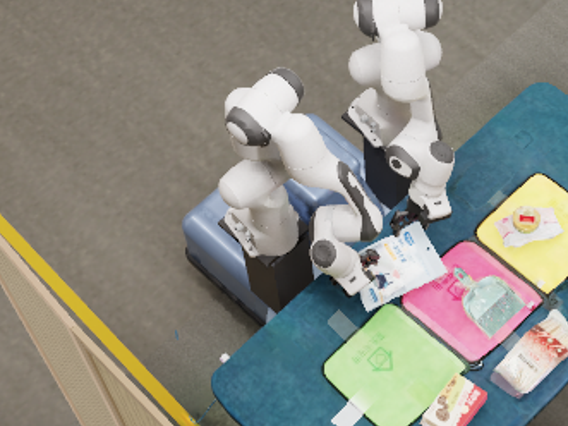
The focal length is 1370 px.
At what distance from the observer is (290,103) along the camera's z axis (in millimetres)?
3295

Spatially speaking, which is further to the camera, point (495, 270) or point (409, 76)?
point (495, 270)

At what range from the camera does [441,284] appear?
3775 millimetres

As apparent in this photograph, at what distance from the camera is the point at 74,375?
335.0 centimetres

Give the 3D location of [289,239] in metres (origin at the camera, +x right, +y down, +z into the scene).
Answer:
(0.014, 0.074, 3.832)

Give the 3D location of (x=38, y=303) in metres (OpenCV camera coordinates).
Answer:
(-0.526, 0.194, 2.957)

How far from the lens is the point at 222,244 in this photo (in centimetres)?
429.3

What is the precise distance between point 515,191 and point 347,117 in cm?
54.6

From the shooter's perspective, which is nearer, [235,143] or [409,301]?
[235,143]

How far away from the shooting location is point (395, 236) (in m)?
3.76

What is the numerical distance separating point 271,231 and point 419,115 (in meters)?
0.52

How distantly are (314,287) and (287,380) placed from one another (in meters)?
0.29

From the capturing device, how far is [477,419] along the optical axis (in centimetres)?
357.2

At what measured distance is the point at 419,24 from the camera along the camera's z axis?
3.41 meters

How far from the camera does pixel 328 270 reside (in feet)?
11.33

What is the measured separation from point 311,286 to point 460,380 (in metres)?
0.51
